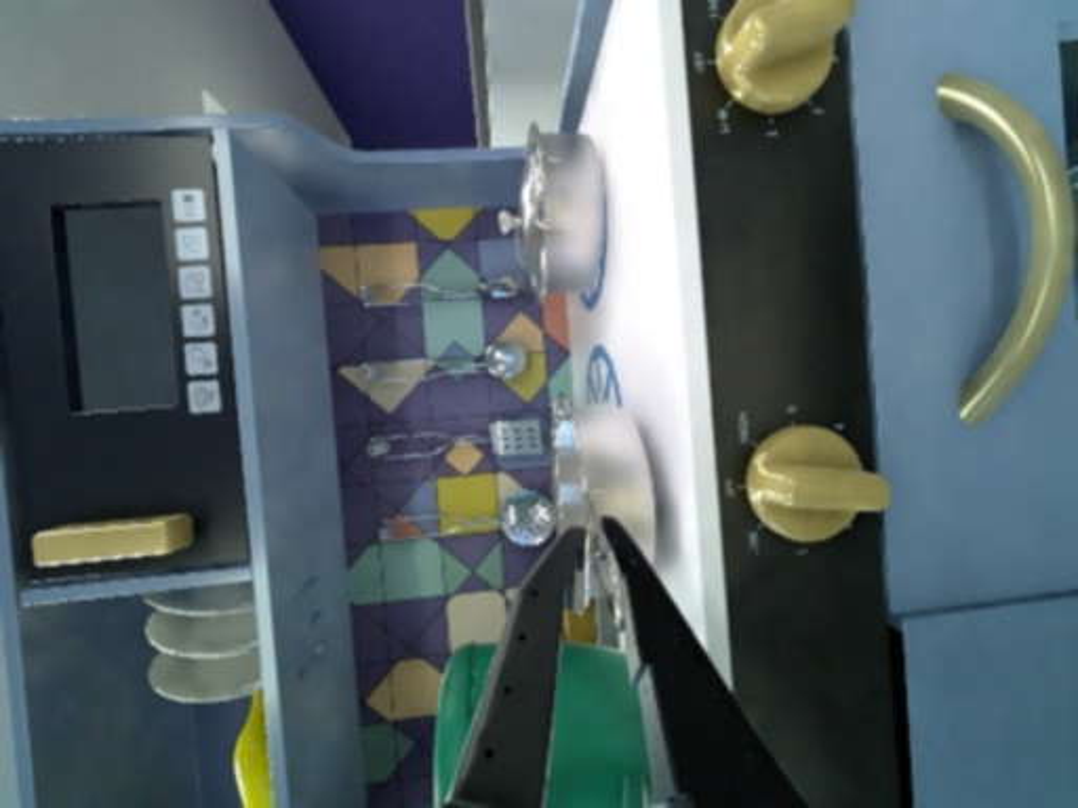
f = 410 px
how wide would u say the stove knob @ (817, 466) is
(Unit: centimetres)
Answer: I'd say 3.9 cm.
Which of the silver slotted spatula @ (512, 436) and the silver pot lid @ (533, 261) is at the front, depth-wise?
Answer: Closer: the silver pot lid
So how far is the stove knob @ (817, 466) from the silver ladle @ (500, 358) in centimetres?
Answer: About 24.8 cm apart.
In terms of distance to the camera, which is greater: the silver pot @ (582, 198) or the stove knob @ (817, 466)?
Answer: The farther one is the silver pot.
